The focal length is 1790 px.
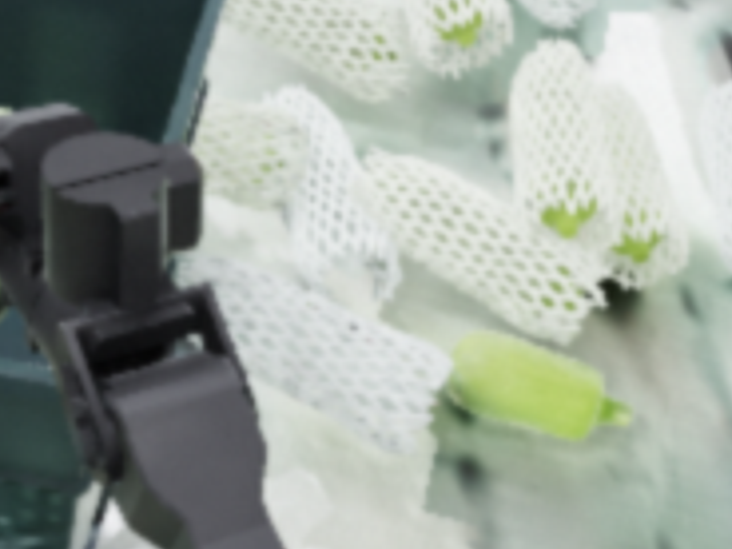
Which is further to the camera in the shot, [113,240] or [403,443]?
[403,443]

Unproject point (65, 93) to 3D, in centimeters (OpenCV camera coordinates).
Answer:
(-23.3, -14.0, 137.5)

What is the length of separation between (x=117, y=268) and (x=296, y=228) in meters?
0.762

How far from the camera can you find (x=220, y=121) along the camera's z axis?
1521 mm

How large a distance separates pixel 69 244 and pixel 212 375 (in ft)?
0.287

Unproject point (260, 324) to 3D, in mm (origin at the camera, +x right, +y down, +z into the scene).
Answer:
(-83, 39, 1409)

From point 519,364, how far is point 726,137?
1.259 feet

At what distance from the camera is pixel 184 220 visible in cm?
95.5

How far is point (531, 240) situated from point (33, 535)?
584 millimetres

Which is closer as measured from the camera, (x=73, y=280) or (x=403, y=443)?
(x=73, y=280)

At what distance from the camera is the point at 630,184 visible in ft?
5.307

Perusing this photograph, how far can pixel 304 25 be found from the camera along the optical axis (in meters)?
1.655

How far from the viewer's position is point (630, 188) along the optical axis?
63.46 inches

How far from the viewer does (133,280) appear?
31.44 inches

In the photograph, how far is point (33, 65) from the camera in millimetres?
1359

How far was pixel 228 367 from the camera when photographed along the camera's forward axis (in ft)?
2.655
